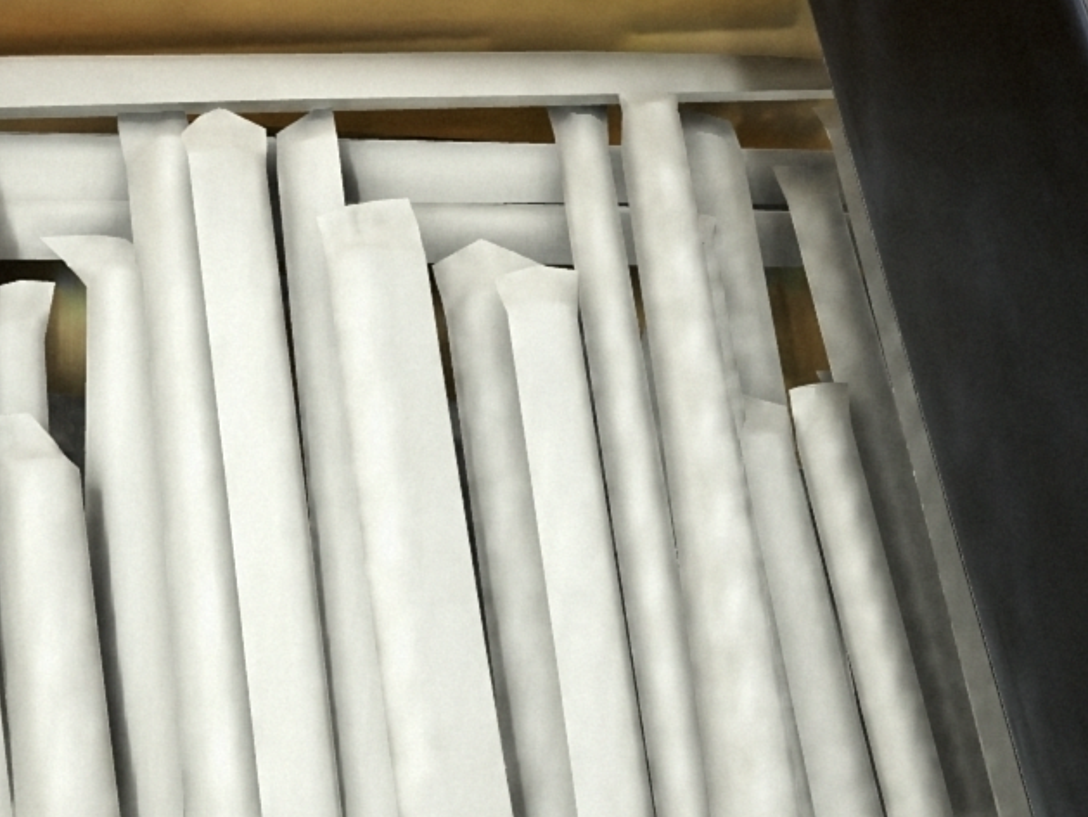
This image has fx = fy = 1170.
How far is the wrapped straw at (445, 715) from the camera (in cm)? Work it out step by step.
Physical span ≈ 1.8 cm
Edges: (386, 725), (494, 707)
Apparent span = √((494 - 386)² + (725 - 707)²) = 109 px
Depth = focal length · physical span / apparent span = 1170 · 1.8 / 109 = 19.3 cm
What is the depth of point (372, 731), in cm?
19.1
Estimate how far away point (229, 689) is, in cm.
18.8
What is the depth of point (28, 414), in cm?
19.5
